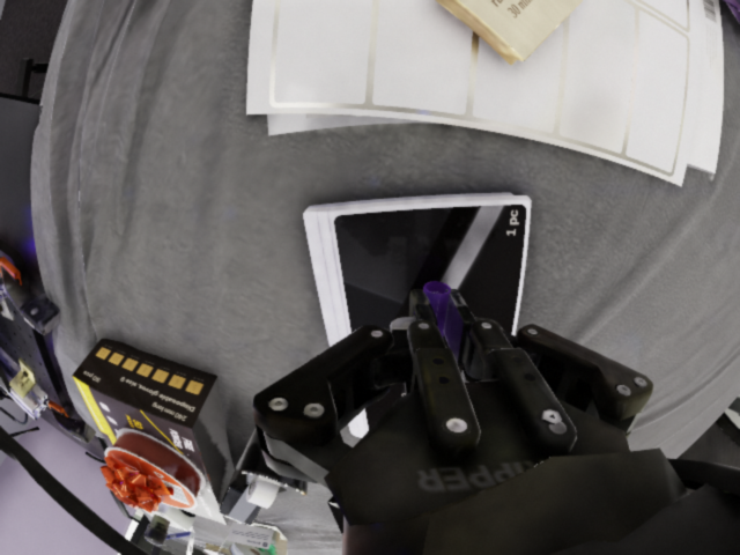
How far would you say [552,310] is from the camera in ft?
0.672

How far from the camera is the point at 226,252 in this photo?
0.196 meters

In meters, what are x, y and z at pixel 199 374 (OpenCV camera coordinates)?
(-0.144, 0.082, 0.246)

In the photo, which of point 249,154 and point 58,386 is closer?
point 249,154

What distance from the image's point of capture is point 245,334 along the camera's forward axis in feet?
0.745

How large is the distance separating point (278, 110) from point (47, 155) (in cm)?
19.6

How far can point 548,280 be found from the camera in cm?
19.4

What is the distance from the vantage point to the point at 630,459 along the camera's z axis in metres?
0.035

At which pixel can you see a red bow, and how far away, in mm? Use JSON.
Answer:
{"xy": [143, 489], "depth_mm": 184}

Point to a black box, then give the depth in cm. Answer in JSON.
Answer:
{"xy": [156, 405], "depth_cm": 20.8}

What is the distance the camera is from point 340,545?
1.503 feet

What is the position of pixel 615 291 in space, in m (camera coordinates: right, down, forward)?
(0.179, 0.011, 0.195)

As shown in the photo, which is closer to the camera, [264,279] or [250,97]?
[250,97]

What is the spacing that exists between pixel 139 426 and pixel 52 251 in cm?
16.7

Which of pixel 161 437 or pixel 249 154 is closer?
pixel 249 154

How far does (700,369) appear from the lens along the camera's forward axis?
0.236 metres

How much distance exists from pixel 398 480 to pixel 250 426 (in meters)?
0.272

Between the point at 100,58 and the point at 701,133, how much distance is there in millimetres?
405

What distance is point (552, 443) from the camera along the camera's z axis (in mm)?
62
